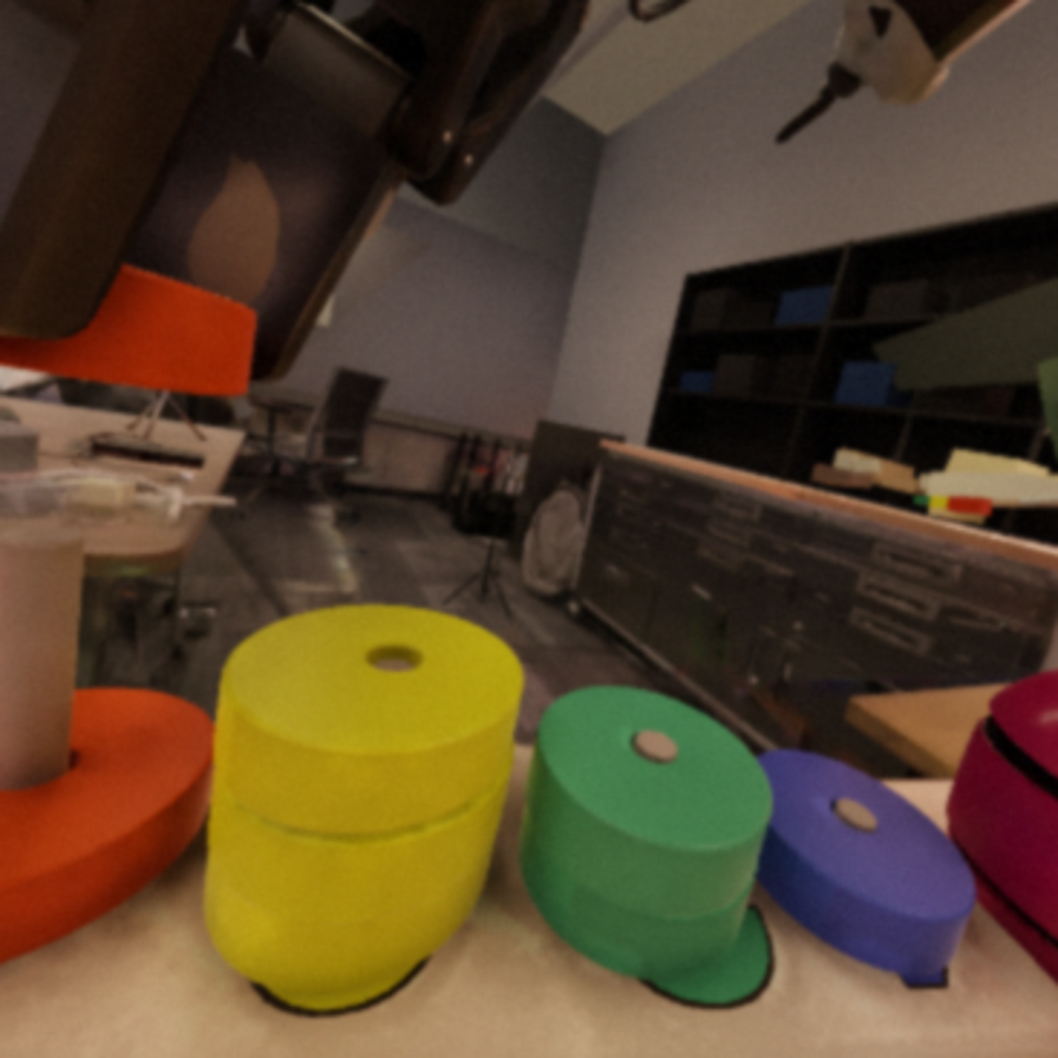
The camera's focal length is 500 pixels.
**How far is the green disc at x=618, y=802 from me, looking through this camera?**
65 mm.

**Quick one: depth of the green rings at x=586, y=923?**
65 mm.

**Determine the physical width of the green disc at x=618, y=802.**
33 mm.

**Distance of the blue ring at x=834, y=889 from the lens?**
74 mm.

